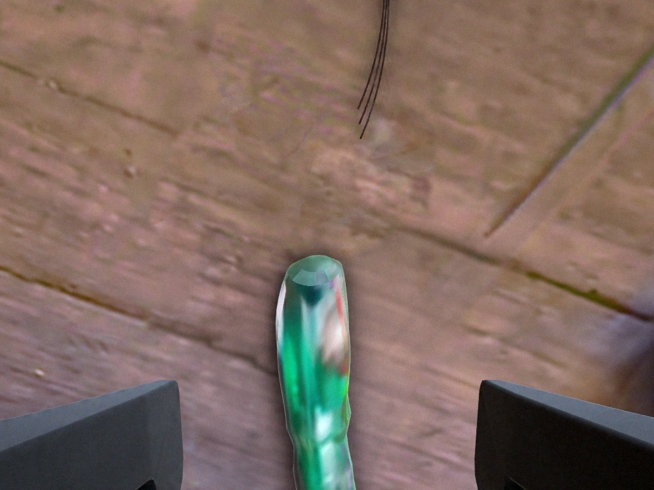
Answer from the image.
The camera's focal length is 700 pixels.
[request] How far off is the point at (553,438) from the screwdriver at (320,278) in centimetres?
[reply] 11.4
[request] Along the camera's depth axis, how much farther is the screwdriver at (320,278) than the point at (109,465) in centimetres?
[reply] 11.2
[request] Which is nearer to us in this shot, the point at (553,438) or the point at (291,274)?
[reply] point at (553,438)
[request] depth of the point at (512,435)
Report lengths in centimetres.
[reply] 7.7
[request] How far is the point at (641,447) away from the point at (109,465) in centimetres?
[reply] 4.6
